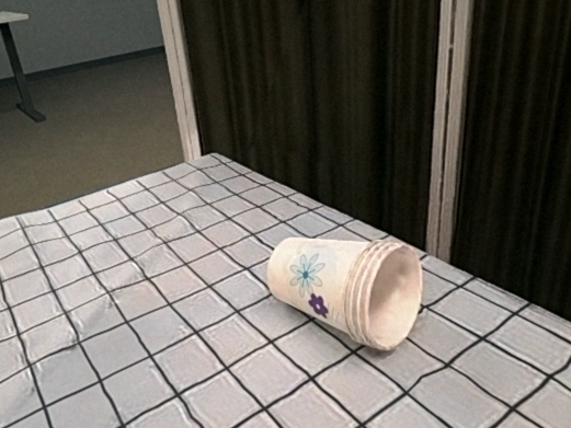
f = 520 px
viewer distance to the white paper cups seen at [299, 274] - 37.5 centimeters.
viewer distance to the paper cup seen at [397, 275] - 38.9 centimeters.
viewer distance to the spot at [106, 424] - 32.9 centimeters.
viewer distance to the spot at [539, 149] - 74.2 centimeters.
